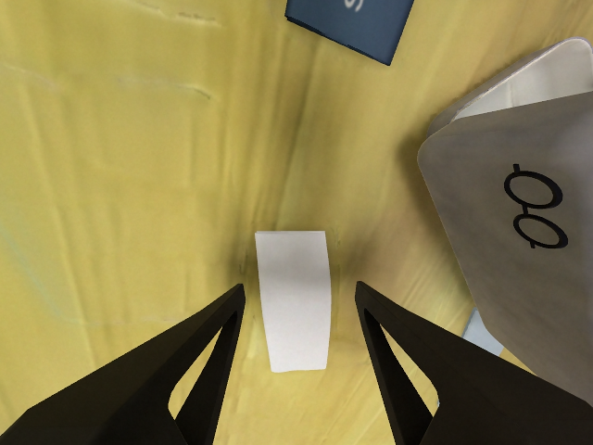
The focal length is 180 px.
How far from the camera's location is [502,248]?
70mm

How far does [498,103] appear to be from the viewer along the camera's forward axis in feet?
0.317

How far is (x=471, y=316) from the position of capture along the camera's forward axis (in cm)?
15.9

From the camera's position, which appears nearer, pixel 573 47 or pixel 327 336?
pixel 573 47

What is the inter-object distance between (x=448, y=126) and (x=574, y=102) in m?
0.034

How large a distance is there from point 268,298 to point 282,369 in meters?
0.091

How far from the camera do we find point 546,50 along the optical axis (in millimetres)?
77

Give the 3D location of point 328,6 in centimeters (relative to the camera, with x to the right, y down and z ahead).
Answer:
(1.4, -9.5, 8.0)

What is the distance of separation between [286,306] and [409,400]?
0.091m

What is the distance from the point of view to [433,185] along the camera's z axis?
0.281 feet

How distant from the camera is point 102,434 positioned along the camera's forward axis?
0.033 m

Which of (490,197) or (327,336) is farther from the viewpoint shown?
(327,336)

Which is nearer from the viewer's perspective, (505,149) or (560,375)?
(505,149)

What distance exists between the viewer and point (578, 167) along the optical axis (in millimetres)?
38

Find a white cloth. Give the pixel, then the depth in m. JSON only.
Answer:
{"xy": [292, 305], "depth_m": 0.146}

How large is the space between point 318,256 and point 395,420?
81 millimetres

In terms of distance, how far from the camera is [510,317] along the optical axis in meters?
0.094

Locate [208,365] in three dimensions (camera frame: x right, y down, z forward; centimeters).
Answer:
(-4.0, 6.4, 8.1)
